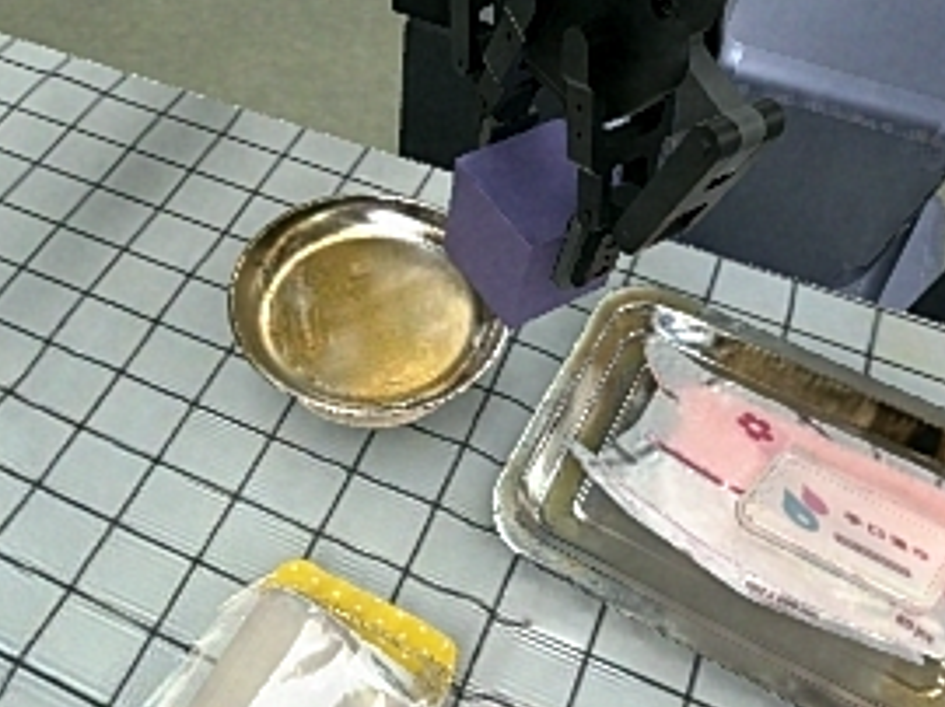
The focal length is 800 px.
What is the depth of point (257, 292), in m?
0.411
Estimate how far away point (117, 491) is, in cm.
42.0
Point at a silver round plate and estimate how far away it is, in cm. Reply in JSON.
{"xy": [393, 288], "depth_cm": 41.8}
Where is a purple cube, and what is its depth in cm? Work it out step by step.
Position in the image: (509, 204)
Endpoints: (490, 147), (552, 308)
Apparent span = sqrt((552 - 490)^2 + (308 - 147)^2) = 173 px
True span ≈ 6.9 cm
Distance = focal length * true span / apparent span = 800 * 6.9 / 173 = 31.9 cm
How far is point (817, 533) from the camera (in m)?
0.385
